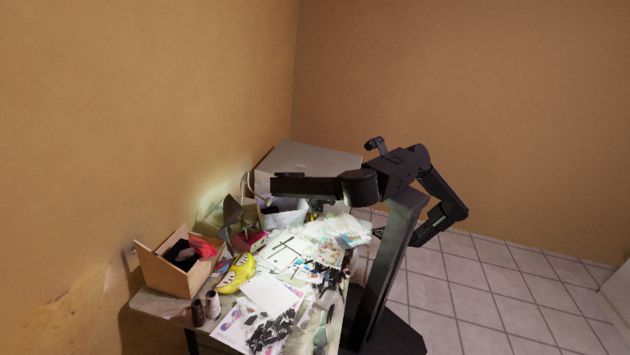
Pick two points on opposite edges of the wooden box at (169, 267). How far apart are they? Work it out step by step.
True size ~ 27.9 cm
Edges: (159, 290), (187, 229)
Size in pixels = sqrt((187 - 159)**2 + (290 - 229)**2) = 67 px
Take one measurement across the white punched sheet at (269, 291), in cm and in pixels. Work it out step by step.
True size ~ 12.8 cm
Edges: (257, 305), (278, 282)
Size in pixels = sqrt((278 - 257)**2 + (305 - 282)**2) = 31 px
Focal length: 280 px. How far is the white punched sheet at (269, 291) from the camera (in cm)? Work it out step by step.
Distance from the camera = focal length * true size / size in pixels = 280 * 12.8 / 31 = 115.6 cm
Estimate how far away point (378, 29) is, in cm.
221.4
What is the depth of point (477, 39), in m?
2.10
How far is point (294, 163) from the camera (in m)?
1.97
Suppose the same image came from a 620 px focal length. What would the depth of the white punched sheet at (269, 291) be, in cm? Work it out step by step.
Distance from the camera = focal length * true size / size in pixels = 620 * 12.8 / 31 = 256.0 cm
